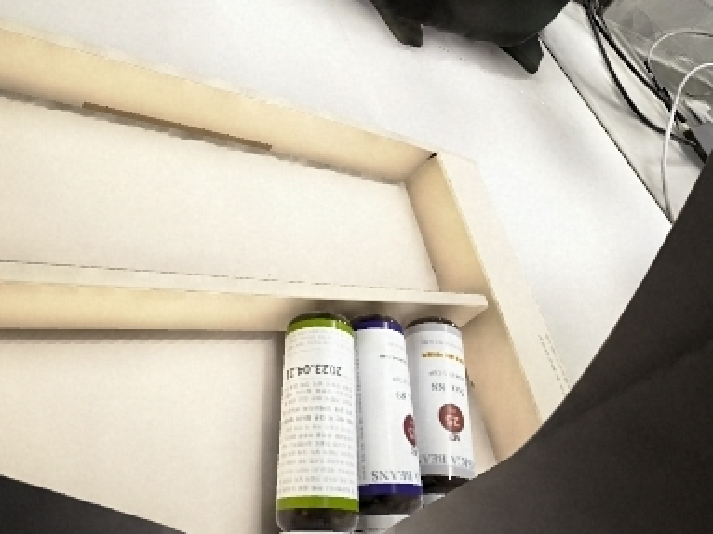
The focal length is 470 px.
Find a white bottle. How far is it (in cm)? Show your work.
Location: (326, 371)
Opposite edges: (317, 311), (317, 531)
Apparent size = 531 - 311 = 220 px
Real size ≈ 6.3 cm
Distance from the camera = focal length * real size / apparent size = 470 * 6.3 / 220 = 13.5 cm
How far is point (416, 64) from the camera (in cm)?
34.4
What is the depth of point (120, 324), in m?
0.141
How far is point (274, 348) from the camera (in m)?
0.168
